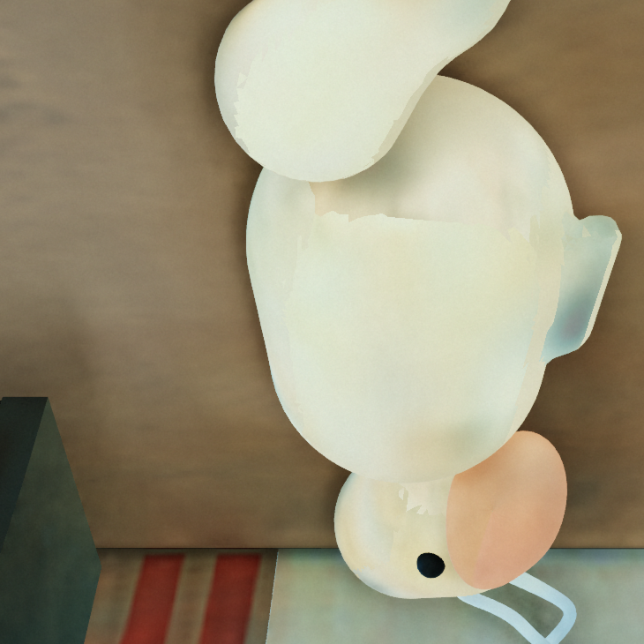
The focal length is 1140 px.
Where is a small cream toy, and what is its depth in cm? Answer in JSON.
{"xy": [387, 253], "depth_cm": 9.1}
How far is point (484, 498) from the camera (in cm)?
11.3
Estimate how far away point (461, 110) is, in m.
0.095
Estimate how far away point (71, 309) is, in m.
0.131
